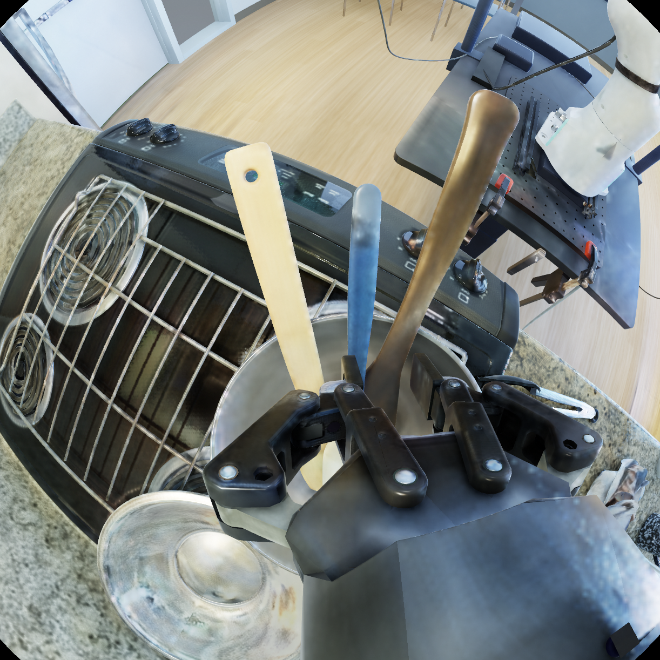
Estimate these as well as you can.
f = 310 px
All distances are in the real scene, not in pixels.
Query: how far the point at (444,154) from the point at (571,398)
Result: roughly 44.0 centimeters
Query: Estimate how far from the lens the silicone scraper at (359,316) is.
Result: roughly 19.3 centimeters
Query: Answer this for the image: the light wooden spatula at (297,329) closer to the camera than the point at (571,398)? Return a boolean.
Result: true
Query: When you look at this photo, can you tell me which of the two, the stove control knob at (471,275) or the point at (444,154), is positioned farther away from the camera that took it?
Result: the point at (444,154)
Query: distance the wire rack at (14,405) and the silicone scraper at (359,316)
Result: roughly 53.4 centimeters
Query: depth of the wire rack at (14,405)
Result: roughly 28.9 centimeters
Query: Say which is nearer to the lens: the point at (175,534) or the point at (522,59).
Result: the point at (175,534)
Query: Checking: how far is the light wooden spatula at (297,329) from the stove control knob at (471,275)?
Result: roughly 26.4 centimeters
